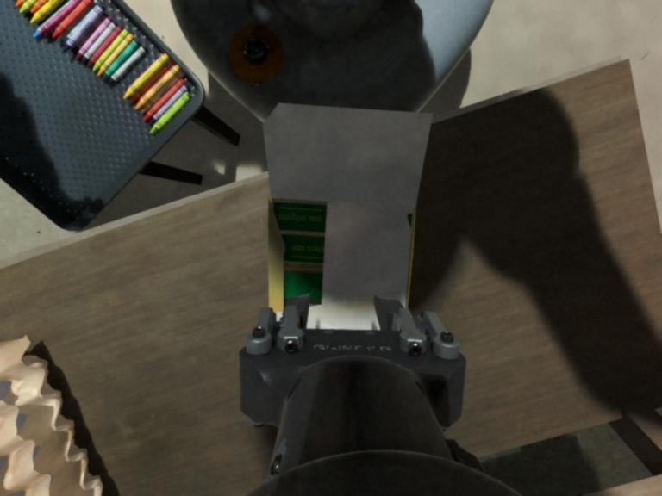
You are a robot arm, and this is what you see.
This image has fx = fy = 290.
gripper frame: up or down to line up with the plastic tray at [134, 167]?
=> up
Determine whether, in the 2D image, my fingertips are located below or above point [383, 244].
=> below
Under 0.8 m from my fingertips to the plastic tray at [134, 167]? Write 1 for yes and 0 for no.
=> 1
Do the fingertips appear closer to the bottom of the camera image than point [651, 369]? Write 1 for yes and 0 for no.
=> 0
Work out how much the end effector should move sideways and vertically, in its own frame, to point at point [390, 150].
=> 0.042 m right / 0.122 m up
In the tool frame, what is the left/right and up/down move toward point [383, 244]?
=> 0.042 m right / 0.037 m up
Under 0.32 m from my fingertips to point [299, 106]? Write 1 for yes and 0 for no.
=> 1
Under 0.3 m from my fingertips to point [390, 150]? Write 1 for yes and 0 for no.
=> 1
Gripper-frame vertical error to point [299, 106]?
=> 0.155 m up
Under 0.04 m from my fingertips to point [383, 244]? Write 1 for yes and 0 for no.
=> 0
